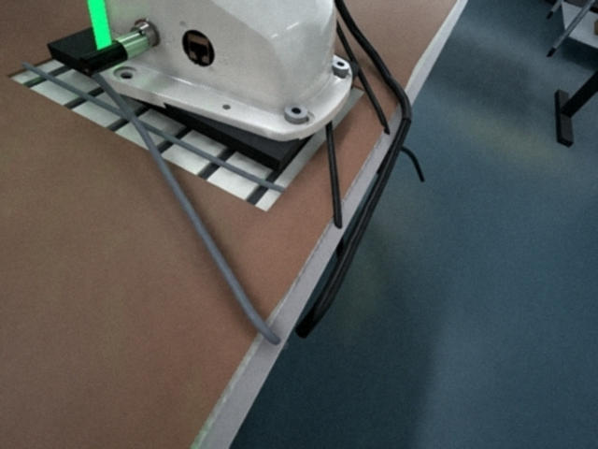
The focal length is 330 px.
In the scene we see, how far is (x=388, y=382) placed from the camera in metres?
0.895

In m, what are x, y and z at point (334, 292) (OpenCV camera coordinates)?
(0.023, 0.042, 0.204)

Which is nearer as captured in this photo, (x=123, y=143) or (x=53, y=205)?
(x=53, y=205)

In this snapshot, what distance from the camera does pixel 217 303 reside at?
0.177 m

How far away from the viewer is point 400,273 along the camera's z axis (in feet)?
3.652

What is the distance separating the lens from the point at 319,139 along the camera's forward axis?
0.280 metres

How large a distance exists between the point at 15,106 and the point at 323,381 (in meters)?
0.850

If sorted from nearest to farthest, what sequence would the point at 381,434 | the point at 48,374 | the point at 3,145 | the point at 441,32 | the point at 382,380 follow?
the point at 48,374 < the point at 3,145 < the point at 441,32 < the point at 381,434 < the point at 382,380

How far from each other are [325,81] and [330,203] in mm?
110

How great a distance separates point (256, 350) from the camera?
0.170m

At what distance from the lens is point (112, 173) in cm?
21.4

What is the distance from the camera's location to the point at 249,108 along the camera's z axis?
0.237 metres

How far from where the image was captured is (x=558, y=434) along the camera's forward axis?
90.0cm

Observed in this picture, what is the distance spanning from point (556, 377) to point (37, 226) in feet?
4.358

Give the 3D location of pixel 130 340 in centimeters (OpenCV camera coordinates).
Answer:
(-8.2, 5.6, 15.8)

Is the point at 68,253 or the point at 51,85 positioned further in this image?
the point at 51,85

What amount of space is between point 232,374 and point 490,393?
3.443ft

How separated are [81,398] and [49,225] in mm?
98

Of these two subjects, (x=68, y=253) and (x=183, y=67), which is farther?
(x=183, y=67)

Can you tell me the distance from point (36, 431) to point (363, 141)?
273 mm

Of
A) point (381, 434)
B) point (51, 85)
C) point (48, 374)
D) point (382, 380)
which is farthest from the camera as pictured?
point (382, 380)

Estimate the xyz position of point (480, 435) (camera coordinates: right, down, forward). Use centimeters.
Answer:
(48.1, 55.7, 86.0)

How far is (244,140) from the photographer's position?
8.88 inches
